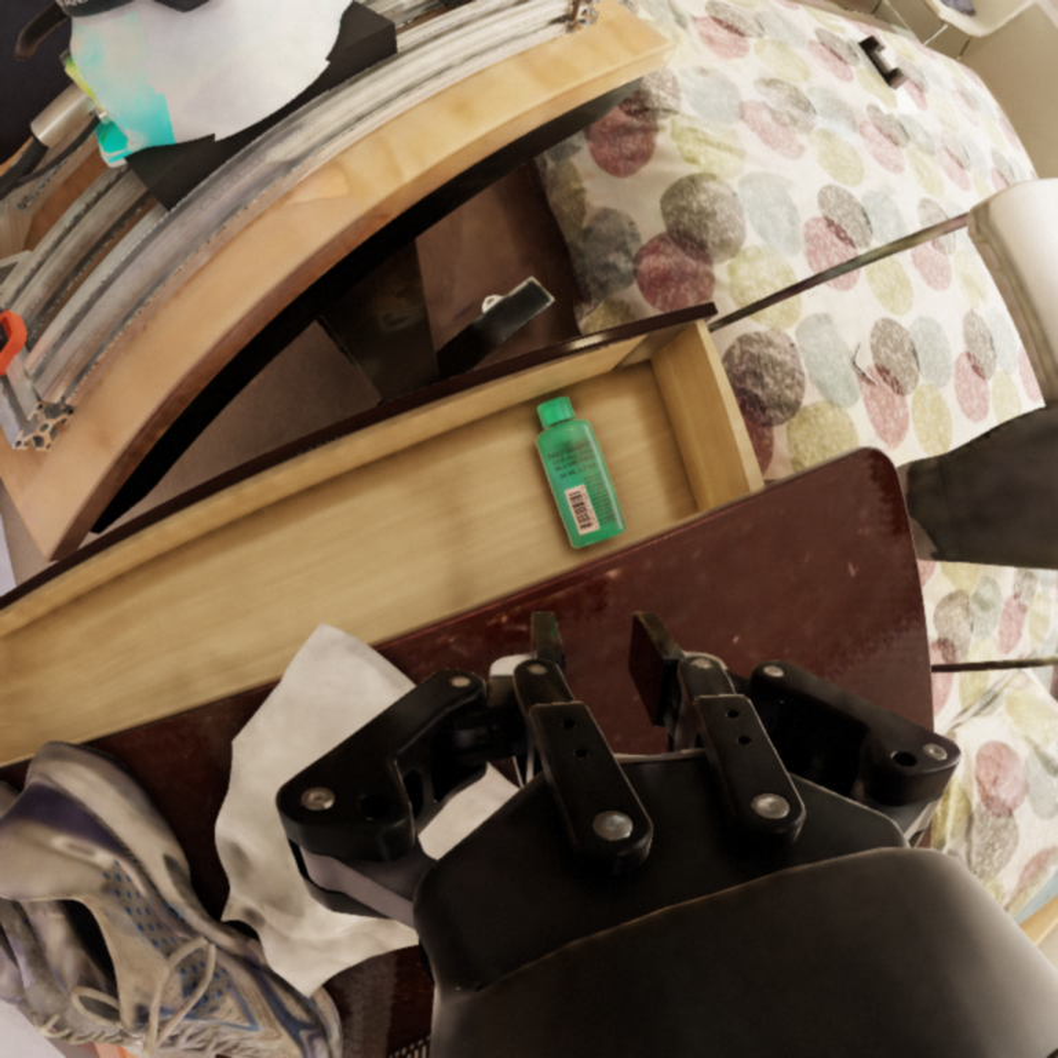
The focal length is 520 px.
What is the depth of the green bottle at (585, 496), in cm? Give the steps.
True span: about 8.2 cm
Edges: (559, 421), (601, 541)
Span in pixels = sqrt((601 - 559)^2 + (541 - 421)^2) = 127 px
Depth = focal length * true span / span in pixels = 520 * 8.2 / 127 = 33.6 cm
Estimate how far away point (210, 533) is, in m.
0.326
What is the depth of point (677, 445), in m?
0.364
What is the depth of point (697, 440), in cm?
33.2
